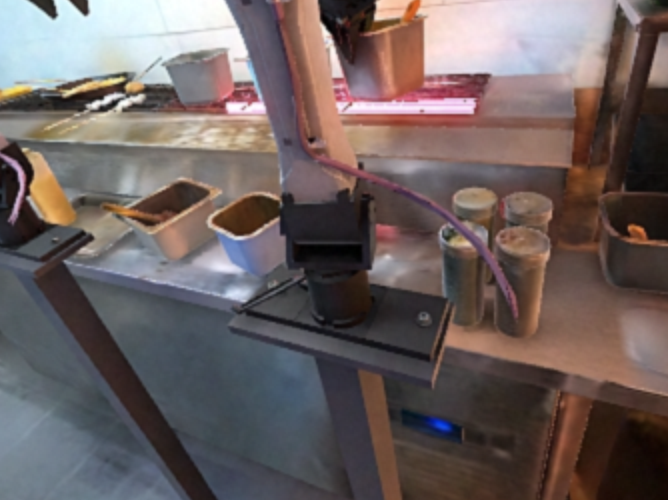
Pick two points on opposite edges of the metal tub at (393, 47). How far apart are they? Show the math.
Actual span: about 13.1 cm
Opposite edges: (342, 72), (423, 47)
Apparent span = sqrt((423 - 342)^2 + (72 - 47)^2) = 85 px
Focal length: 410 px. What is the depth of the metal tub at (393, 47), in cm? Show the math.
Distance = focal length * actual span / apparent span = 410 * 13.1 / 85 = 63.2 cm
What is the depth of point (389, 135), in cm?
74.2
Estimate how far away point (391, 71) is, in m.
0.61
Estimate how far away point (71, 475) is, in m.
1.30
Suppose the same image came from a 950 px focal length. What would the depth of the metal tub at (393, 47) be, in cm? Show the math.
Distance = focal length * actual span / apparent span = 950 * 13.1 / 85 = 146.4 cm
